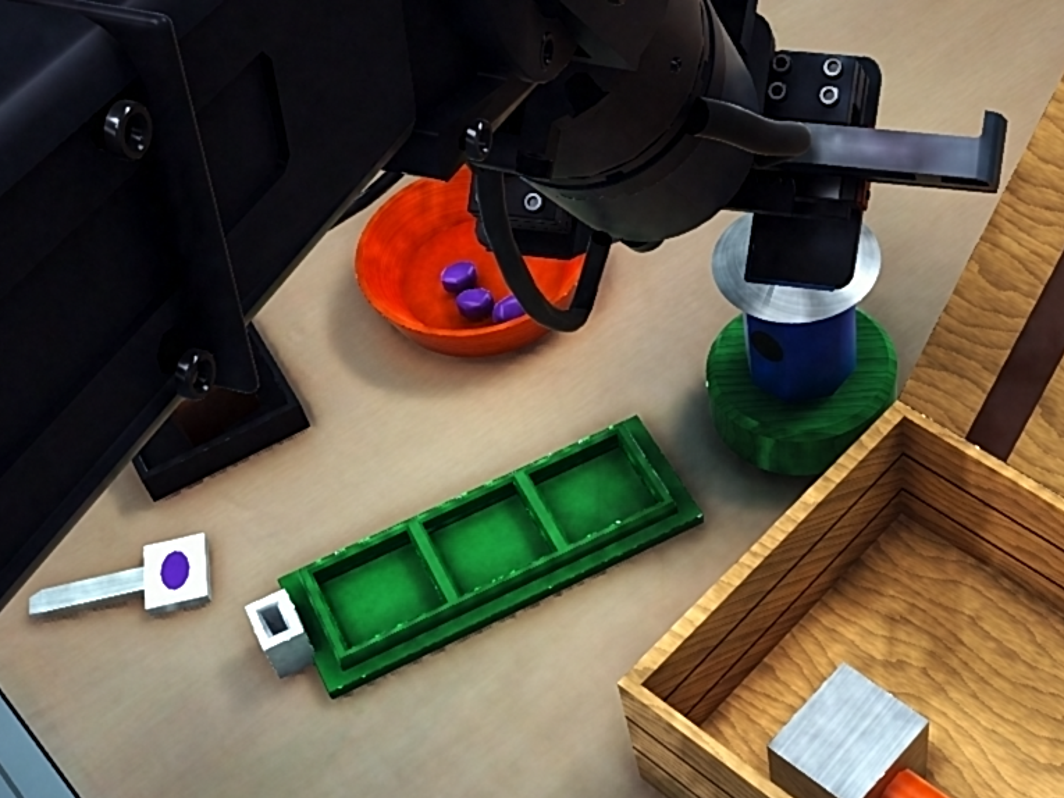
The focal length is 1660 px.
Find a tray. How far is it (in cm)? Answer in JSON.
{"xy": [518, 562], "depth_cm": 58.9}
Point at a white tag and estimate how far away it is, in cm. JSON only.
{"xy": [175, 584], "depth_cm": 59.2}
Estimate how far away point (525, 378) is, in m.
0.644
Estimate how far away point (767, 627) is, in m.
0.542
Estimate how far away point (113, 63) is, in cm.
16.9
